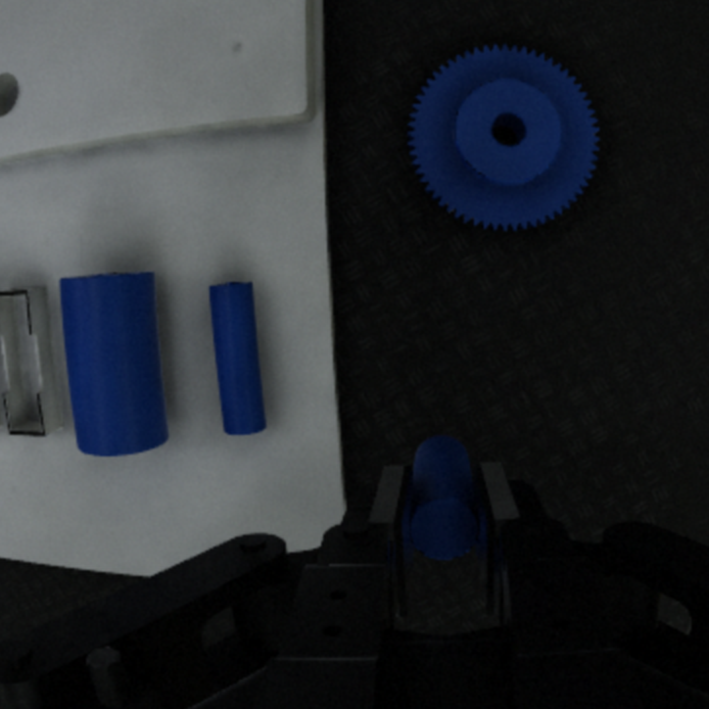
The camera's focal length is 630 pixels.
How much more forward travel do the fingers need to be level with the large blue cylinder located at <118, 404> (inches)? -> That'd be 1.3 in.
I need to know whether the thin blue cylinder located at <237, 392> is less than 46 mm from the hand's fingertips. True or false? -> false
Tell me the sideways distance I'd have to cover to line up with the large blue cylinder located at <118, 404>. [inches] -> 4.0 in left to line up with the large blue cylinder located at <118, 404>.
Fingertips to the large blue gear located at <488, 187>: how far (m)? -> approx 0.103 m
